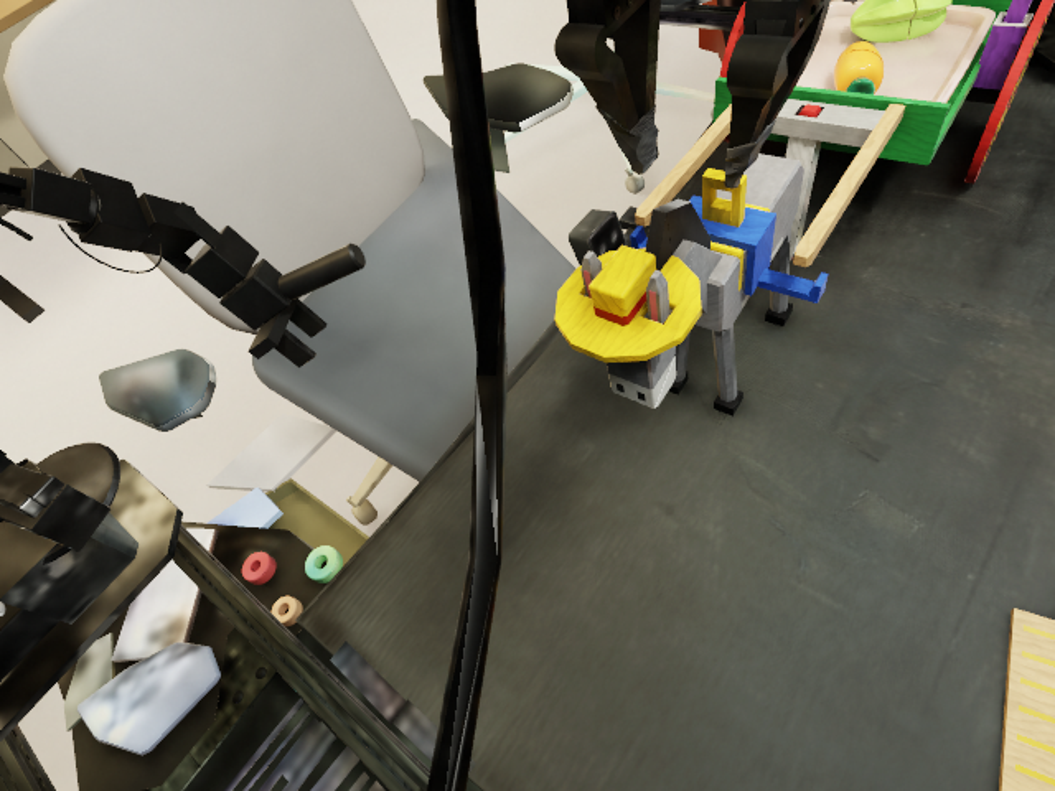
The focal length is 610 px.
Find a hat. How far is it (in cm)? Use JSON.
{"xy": [615, 295], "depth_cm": 28.3}
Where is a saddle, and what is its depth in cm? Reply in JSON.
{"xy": [740, 228], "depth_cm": 37.2}
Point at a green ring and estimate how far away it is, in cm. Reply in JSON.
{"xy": [325, 574], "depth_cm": 64.3}
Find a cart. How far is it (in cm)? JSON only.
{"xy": [856, 127], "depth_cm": 41.7}
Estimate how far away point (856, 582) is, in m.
0.386
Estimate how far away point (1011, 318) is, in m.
0.464
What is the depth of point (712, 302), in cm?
37.5
